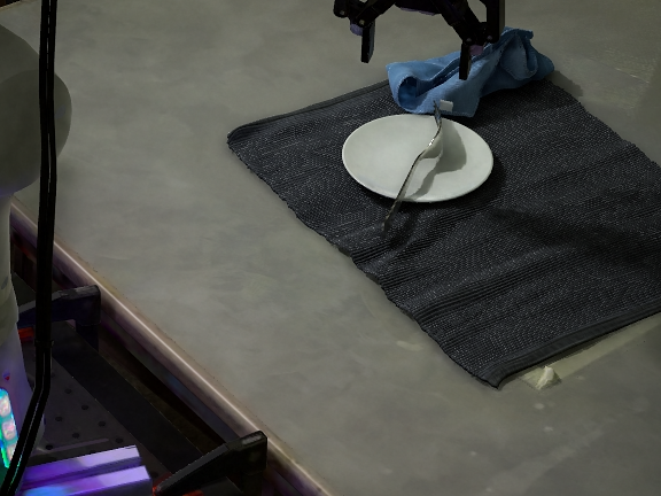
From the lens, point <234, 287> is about 2.12 metres away.
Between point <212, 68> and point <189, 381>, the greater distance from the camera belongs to point <212, 68>.
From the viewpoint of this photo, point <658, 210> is 2.23 metres away.
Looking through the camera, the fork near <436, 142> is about 2.26 metres away.
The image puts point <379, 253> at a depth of 2.16 metres.
